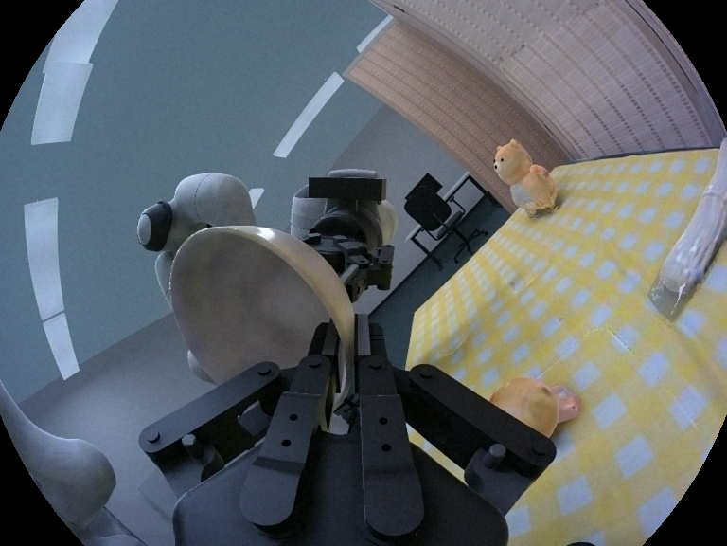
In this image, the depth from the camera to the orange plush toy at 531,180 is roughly 50 cm.
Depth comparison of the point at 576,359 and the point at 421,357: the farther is the point at 421,357.
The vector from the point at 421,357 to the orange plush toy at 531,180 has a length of 48 cm.
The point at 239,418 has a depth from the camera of 9 cm.
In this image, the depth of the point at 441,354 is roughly 51 cm.
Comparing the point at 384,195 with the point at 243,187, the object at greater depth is the point at 243,187.
